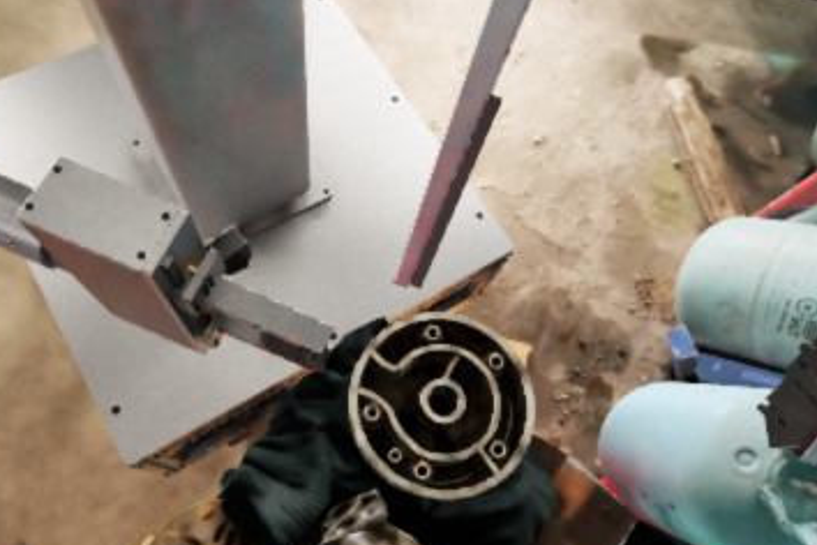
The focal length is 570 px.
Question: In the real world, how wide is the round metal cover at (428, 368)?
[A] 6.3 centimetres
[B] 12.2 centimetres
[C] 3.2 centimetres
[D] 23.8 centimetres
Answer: B

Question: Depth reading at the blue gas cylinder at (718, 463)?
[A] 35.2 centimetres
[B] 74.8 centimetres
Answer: B

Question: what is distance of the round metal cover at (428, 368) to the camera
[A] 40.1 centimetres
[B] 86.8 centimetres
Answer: A

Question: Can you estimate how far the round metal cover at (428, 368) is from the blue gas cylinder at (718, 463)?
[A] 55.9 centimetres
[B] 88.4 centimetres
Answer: A

